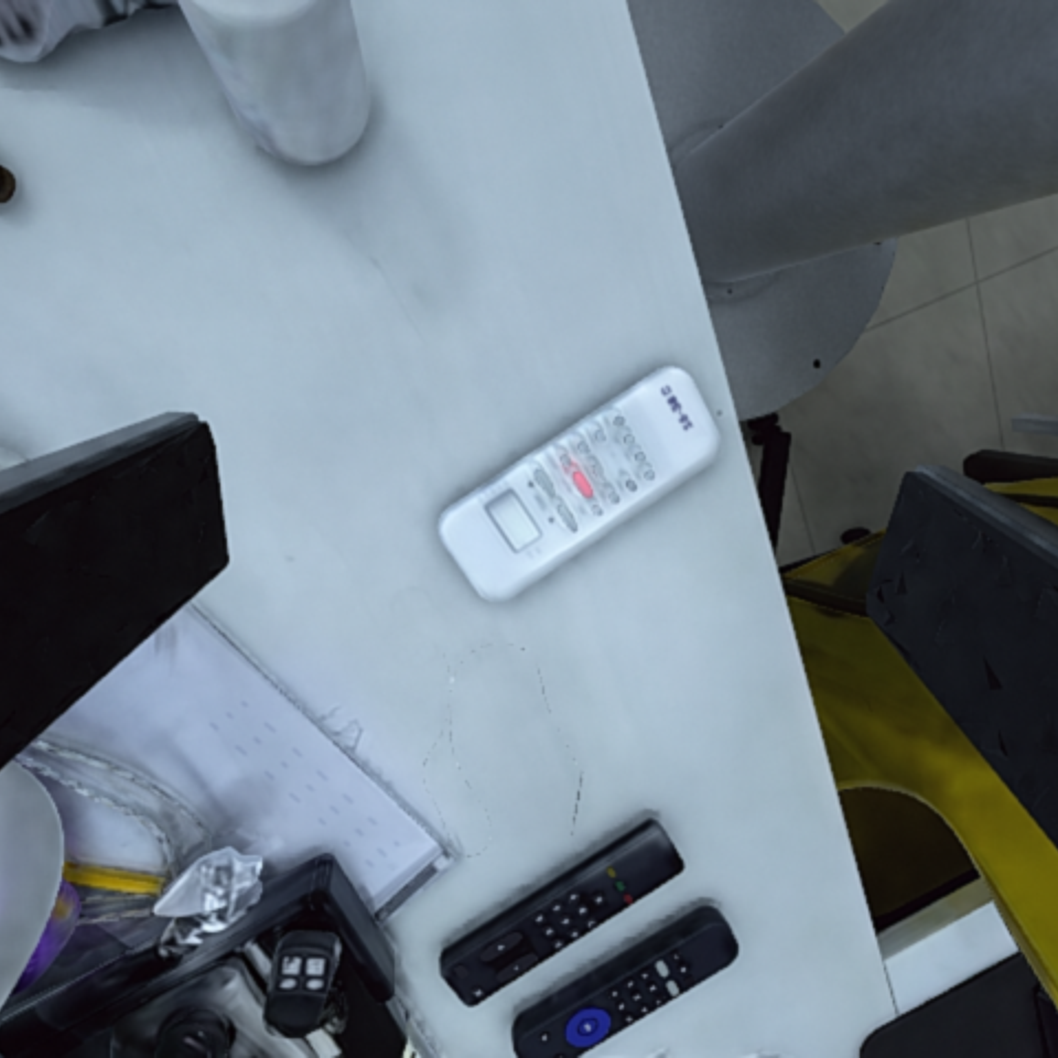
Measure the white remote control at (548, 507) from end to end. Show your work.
Actual span ≈ 13.6 cm
Endpoints: (459, 566), (705, 404)
Span in pixels = √((705 - 459)² + (566 - 404)²) = 295 px
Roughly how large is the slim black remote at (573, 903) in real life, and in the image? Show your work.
Actual span ≈ 14.1 cm
Endpoints: (447, 984), (672, 840)
Span in pixels = √((672 - 447)² + (984 - 840)²) = 267 px
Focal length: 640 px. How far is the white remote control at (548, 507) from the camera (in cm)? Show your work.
Distance = focal length × actual span / span in pixels = 640 × 13.6 / 295 = 29.5 cm
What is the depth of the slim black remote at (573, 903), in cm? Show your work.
Distance = focal length × actual span / span in pixels = 640 × 14.1 / 267 = 33.8 cm
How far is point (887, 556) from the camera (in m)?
0.090
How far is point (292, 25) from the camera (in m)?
0.161
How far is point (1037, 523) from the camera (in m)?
0.069
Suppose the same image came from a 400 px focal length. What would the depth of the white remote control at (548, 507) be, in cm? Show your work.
Distance = focal length × actual span / span in pixels = 400 × 13.6 / 295 = 18.4 cm
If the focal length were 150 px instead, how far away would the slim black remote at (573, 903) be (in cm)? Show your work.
Distance = focal length × actual span / span in pixels = 150 × 14.1 / 267 = 7.9 cm
